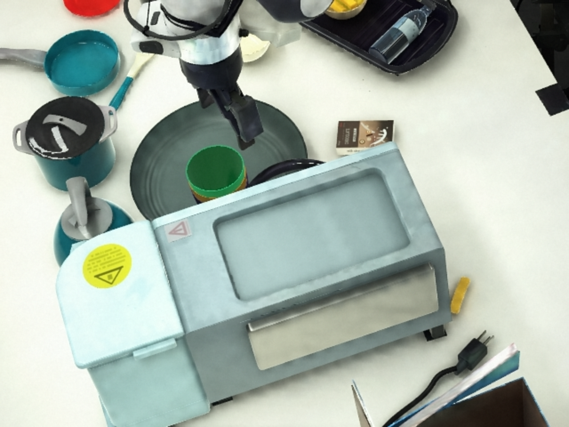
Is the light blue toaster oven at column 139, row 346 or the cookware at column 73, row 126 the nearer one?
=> the light blue toaster oven
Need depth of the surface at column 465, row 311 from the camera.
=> around 2.05 m
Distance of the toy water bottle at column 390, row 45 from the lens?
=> around 2.28 m
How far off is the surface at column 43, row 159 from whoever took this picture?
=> around 2.19 m
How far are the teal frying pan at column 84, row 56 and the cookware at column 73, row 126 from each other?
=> around 0.23 m
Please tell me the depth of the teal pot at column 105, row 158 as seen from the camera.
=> around 2.23 m
